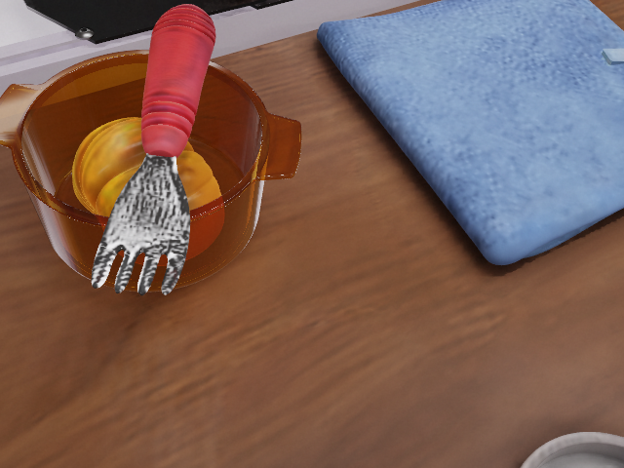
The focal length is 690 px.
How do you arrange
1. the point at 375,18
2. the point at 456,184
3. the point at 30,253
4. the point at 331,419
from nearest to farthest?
the point at 331,419 → the point at 30,253 → the point at 456,184 → the point at 375,18

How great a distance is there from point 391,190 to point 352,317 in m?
0.063

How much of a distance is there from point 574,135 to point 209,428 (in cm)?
19.2

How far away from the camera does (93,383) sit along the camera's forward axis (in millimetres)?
215

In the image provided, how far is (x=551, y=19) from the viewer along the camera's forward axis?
1.126ft

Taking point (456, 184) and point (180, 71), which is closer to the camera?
point (180, 71)

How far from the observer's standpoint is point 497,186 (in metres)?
0.266

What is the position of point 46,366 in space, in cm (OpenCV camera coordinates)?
(-8.5, 4.2, 21.7)

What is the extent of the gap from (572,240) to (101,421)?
0.610 ft

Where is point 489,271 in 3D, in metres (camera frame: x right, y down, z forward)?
(0.066, 0.014, 0.258)

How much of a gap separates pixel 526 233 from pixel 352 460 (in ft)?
0.346

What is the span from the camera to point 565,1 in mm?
356

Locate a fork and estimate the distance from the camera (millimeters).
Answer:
(173, 69), 224 millimeters

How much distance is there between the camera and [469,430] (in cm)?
21.8

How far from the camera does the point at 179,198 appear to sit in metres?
0.207

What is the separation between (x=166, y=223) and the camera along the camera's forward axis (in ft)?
0.664

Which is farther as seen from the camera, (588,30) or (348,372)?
(588,30)

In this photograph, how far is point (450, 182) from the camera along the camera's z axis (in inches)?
10.45
